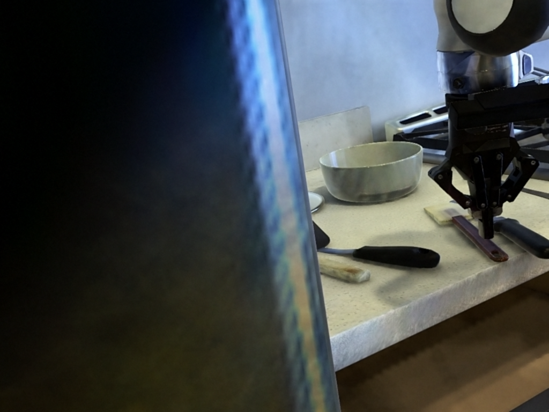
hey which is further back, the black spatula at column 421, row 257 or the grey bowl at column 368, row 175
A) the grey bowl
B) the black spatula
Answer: A
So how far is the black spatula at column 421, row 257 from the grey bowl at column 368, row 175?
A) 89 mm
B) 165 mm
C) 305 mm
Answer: C
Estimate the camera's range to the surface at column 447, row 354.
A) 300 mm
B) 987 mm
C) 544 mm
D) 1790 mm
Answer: B
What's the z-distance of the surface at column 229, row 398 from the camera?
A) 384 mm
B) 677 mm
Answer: A
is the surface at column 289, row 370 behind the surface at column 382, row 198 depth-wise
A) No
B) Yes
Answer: A
